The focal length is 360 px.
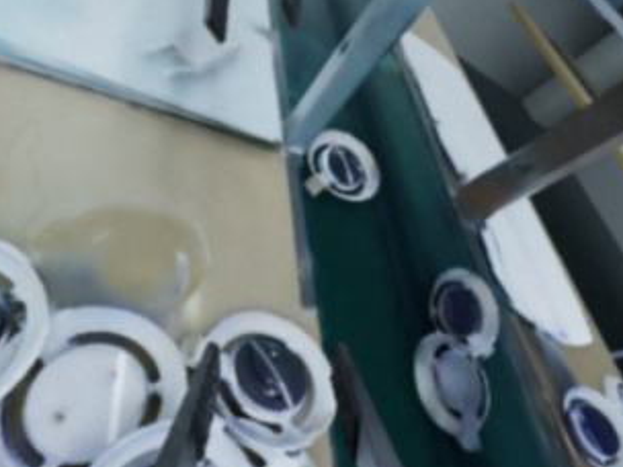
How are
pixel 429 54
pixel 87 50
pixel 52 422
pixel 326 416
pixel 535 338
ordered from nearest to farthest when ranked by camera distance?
pixel 52 422
pixel 326 416
pixel 87 50
pixel 535 338
pixel 429 54

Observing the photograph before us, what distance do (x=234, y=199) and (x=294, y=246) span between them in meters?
0.097

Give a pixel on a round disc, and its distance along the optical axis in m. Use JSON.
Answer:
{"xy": [343, 160], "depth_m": 0.596}

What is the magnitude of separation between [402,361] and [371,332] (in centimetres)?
5.9

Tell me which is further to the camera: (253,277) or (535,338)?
(535,338)

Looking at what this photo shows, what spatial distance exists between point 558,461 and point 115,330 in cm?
65.8

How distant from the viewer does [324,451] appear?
13.59 inches

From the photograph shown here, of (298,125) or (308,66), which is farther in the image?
(308,66)

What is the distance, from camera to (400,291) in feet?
1.848

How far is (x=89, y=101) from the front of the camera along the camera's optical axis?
383 mm

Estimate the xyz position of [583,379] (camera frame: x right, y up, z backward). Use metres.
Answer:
(0.517, -0.288, -0.740)

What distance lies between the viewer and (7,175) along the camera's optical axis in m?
0.293

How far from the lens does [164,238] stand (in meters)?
0.356

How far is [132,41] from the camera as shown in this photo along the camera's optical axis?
17.38 inches

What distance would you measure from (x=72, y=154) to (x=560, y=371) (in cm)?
85.8

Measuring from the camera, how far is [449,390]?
0.478 m

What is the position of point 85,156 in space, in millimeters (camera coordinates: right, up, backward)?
(-236, 79, -347)

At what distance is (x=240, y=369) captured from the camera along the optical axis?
1.006ft
